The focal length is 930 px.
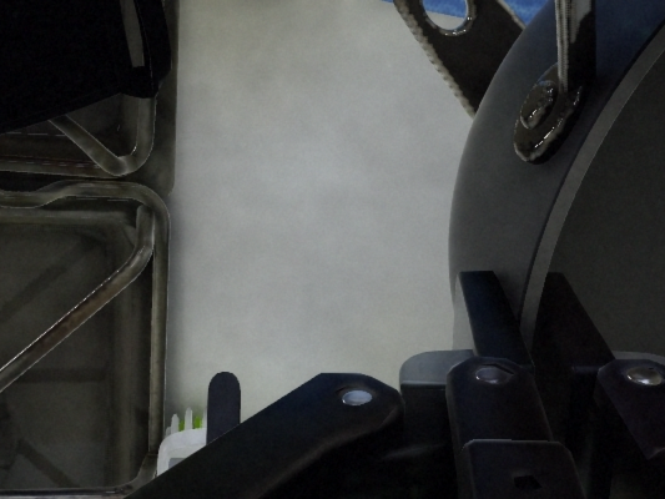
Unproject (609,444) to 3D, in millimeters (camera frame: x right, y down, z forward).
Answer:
(37, 26, 124)

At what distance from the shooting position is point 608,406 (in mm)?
121

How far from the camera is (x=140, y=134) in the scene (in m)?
0.349

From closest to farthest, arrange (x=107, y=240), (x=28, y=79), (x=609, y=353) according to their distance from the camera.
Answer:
(x=609, y=353), (x=28, y=79), (x=107, y=240)

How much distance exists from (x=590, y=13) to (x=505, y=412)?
0.191 ft

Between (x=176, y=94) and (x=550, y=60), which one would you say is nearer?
(x=550, y=60)

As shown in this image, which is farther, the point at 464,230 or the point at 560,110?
the point at 464,230

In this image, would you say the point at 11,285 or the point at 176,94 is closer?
the point at 176,94

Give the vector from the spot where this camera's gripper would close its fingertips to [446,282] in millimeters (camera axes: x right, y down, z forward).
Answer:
(17, 0, 225)

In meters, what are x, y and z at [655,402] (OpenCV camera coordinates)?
(0.041, 0.019, 0.118)

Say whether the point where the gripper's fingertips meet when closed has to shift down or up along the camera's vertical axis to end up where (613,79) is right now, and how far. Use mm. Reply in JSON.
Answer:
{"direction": "up", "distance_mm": 39}

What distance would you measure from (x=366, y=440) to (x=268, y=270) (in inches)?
10.69

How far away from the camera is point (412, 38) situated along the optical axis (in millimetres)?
360

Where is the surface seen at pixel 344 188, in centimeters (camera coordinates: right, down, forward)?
(0.5, -2.4, 37.6)

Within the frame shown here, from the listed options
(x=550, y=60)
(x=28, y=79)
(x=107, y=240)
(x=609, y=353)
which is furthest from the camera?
(x=107, y=240)

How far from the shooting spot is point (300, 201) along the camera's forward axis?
1.229 feet

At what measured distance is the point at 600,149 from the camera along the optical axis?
222 millimetres

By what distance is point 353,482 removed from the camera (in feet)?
0.383

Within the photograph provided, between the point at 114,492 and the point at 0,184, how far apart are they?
0.418 feet

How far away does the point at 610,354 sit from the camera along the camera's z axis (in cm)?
13.6

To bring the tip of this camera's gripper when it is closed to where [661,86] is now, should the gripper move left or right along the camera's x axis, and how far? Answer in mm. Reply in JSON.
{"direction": "right", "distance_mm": 46}

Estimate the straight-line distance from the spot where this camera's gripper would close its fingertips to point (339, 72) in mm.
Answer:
209

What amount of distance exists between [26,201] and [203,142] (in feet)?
0.231

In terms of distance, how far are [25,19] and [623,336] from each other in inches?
7.64

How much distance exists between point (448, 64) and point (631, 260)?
0.068 metres

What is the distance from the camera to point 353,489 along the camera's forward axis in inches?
4.61

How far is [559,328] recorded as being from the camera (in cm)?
14.3
